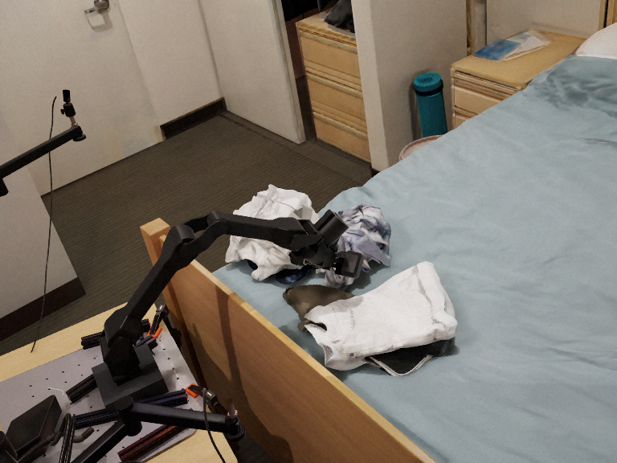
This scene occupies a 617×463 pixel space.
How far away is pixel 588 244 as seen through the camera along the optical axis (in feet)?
5.94

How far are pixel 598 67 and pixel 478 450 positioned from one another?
1.64m

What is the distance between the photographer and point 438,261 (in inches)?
73.89

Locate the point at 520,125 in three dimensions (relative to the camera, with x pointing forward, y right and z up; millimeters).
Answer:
(2379, 730, 364)

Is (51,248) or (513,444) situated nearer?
(513,444)

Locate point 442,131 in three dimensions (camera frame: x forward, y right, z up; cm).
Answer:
(342.0, 66.3, 49.6)

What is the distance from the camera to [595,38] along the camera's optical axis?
258.0 centimetres

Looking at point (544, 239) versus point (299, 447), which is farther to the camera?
point (544, 239)

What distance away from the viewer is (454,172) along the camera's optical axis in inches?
86.57

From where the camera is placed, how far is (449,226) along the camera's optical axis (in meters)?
1.97

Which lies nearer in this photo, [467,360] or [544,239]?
[467,360]

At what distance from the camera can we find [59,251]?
124.35 inches

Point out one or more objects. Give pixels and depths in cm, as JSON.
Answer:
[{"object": "black cloth", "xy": [395, 366], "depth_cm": 157.0}, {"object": "white cloth", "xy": [391, 317], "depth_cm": 163.6}, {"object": "dresser", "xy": [349, 60], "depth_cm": 353.7}]

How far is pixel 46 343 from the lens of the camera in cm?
183.8

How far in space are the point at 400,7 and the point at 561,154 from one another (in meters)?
1.31

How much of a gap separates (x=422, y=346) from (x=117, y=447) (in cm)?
71.1

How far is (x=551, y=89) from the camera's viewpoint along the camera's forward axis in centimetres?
244.5

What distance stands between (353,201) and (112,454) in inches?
40.97
